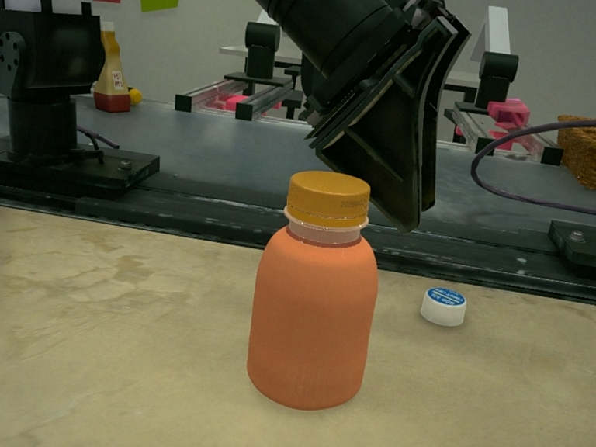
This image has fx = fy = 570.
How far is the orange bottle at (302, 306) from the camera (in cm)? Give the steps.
Real span ~ 6.1 cm
Endpoints: (253, 300), (373, 315)
Span in pixels = sqrt((373 - 253)**2 + (315 - 300)**2) = 121 px
Depth = focal length * real span / span in pixels = 570 * 6.1 / 121 = 28.7 cm
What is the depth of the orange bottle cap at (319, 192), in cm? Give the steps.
Real span ~ 3.9 cm
Endpoints: (288, 189), (368, 199)
Span in pixels = sqrt((368 - 288)**2 + (199 - 189)**2) = 81 px
Depth = focal length * real span / span in pixels = 570 * 3.9 / 81 = 27.4 cm
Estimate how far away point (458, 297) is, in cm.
40.6
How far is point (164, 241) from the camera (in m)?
0.478
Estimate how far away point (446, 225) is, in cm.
59.3
